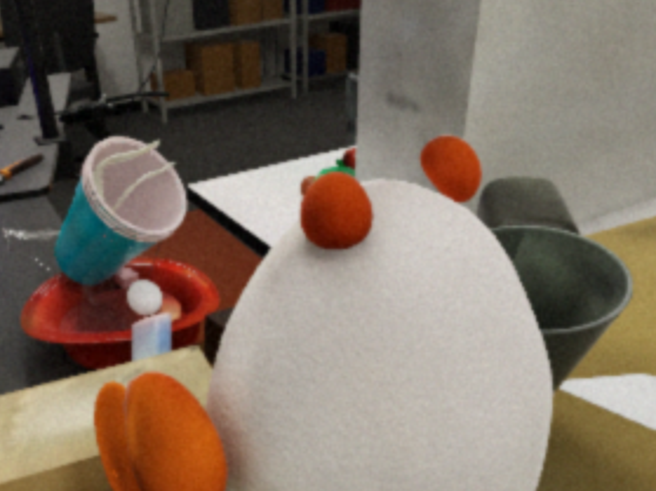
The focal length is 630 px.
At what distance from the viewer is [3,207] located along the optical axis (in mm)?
883

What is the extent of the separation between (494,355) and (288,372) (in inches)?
3.17

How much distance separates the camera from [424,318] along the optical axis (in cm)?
24.8

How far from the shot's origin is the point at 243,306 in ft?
0.907

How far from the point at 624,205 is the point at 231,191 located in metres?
0.629

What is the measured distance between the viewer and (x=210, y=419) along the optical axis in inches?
10.66

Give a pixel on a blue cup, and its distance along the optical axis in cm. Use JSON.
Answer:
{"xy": [114, 179], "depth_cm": 55.6}

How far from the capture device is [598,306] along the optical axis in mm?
414

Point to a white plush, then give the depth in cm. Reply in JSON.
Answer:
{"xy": [356, 377], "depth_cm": 24.5}

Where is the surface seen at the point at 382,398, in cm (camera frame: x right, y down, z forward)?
(1.7, 5.9, 24.4)

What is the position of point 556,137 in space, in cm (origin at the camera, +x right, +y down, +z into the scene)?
(27.7, -13.4, 91.1)

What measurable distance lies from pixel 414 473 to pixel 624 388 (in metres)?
0.304

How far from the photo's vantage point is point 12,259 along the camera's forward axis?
72.8cm

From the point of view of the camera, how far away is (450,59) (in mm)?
797

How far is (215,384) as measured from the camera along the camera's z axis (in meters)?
0.279

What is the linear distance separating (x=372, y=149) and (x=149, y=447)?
76.7cm
